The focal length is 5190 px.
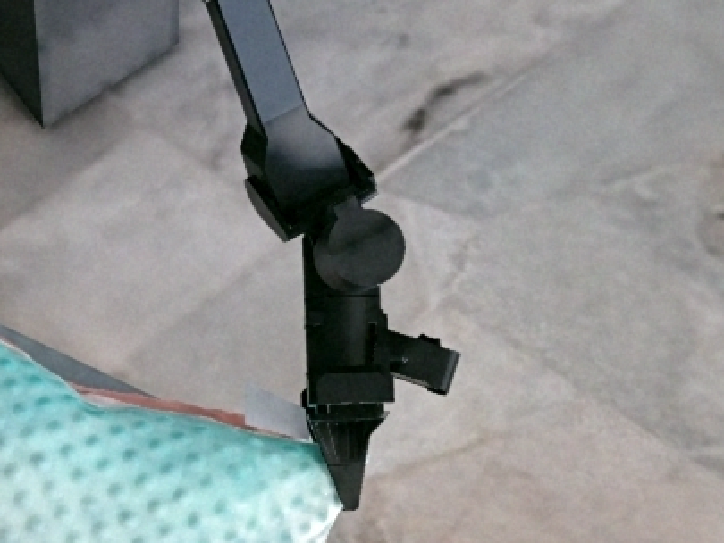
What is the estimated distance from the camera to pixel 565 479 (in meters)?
4.26

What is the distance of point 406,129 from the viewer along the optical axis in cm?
438.0

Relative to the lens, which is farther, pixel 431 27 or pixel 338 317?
pixel 431 27

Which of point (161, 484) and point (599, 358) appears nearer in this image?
point (161, 484)

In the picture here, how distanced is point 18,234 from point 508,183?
0.41m

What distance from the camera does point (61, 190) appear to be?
4350mm

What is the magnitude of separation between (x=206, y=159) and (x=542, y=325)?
31.7 centimetres

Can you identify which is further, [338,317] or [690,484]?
[690,484]

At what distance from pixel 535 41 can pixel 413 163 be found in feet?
0.51

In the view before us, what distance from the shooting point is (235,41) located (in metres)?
3.75

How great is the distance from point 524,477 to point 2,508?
2.212 feet

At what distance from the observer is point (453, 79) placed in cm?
439.9

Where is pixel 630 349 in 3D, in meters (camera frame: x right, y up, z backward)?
(0.222, -0.064, -4.309)

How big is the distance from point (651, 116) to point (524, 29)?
0.13m

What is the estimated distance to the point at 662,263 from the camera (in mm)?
4339

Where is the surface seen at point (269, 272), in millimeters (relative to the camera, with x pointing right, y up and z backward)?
(-78, -1, -4327)

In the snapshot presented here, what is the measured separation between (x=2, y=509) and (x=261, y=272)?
25.96 inches

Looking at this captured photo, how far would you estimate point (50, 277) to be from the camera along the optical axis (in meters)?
4.32

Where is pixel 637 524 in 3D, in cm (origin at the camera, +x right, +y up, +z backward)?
(22.5, -20.7, -425.1)

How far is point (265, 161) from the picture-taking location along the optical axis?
3789mm

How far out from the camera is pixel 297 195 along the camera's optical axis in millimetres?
3803
